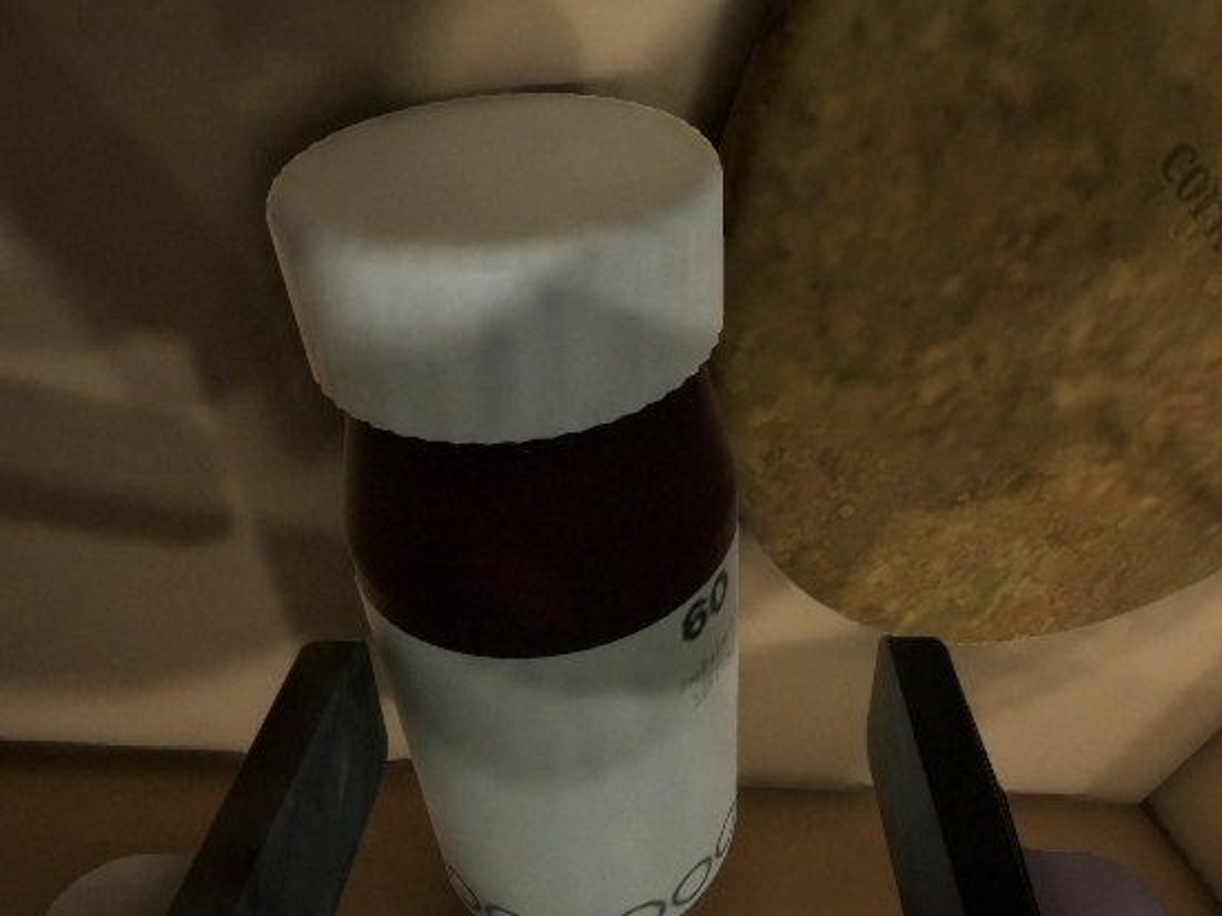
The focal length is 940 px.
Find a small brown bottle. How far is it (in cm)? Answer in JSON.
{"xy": [559, 238], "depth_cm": 7.8}
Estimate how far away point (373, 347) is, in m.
0.082
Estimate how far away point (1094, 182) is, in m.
0.138
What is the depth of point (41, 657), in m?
0.137
